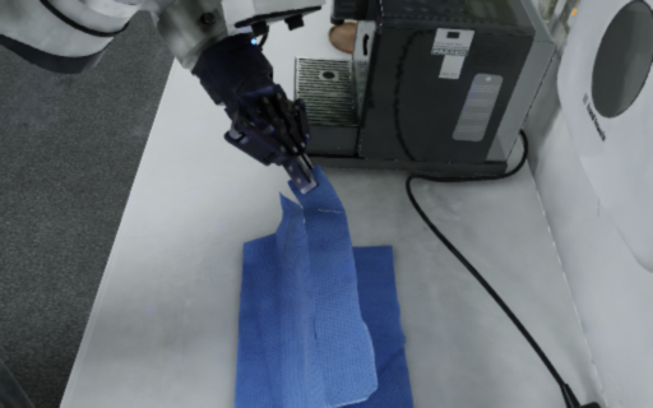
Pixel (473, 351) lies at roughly 65.5 centimetres from the camera.
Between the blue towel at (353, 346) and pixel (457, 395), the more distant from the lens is pixel (457, 395).
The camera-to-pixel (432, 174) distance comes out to 84.6 centimetres.
